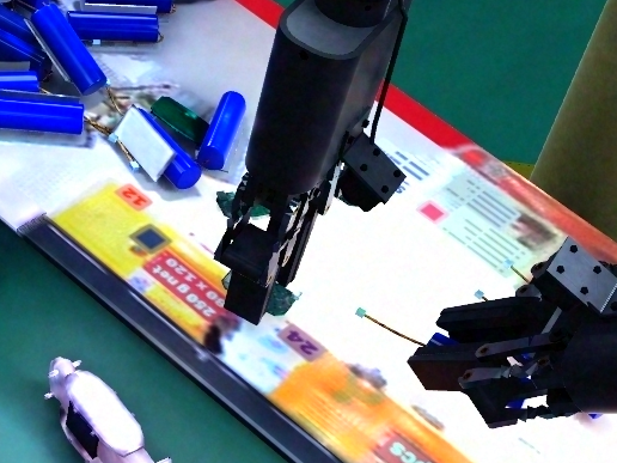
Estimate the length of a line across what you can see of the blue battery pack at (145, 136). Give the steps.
Actual size: about 2.6 cm
Edge pixels: (130, 152), (158, 124)
Apparent size = sqrt((158 - 130)^2 + (152 - 124)^2) = 40 px
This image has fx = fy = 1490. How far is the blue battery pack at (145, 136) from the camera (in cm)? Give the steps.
Distance = focal length * actual size / apparent size = 1490 * 2.6 / 40 = 96.8 cm
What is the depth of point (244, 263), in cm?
80.0
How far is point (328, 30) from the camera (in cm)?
72.0
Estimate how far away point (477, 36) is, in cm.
251.9
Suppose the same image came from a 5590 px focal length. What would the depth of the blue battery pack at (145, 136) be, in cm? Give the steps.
Distance = focal length * actual size / apparent size = 5590 * 2.6 / 40 = 363.4 cm
